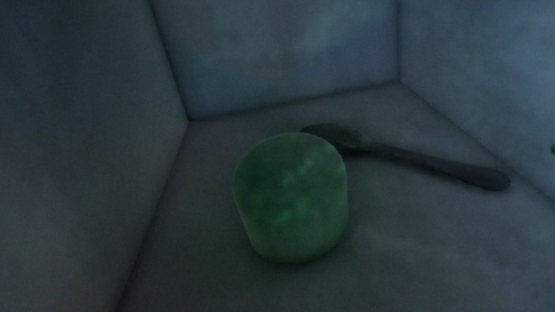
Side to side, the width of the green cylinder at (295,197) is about 0.057 m.
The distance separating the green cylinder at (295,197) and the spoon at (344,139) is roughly 0.121 m.
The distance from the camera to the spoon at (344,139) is 0.268 m.
